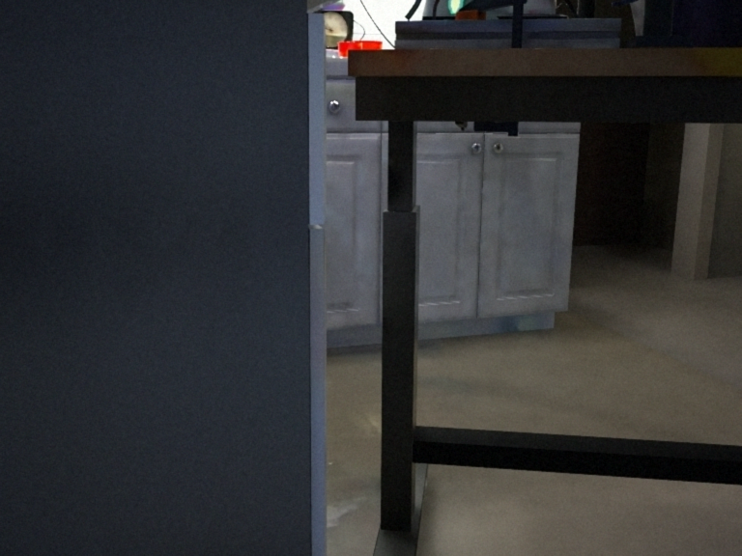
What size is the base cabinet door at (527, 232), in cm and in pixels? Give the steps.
Physical span ≈ 60.8 cm
Endpoints: (524, 314), (531, 133)
Span in the image = √((531 − 524)² + (314 − 133)²) = 181 px
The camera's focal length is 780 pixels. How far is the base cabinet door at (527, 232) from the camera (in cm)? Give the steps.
Distance from the camera = focal length × physical span ÷ span in the image = 780 × 60.8 ÷ 181 = 262.0 cm
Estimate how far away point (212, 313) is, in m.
0.581
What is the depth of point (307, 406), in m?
0.622
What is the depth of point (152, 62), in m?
0.532
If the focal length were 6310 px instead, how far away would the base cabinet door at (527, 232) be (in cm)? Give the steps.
Distance from the camera = focal length × physical span ÷ span in the image = 6310 × 60.8 ÷ 181 = 2119.6 cm
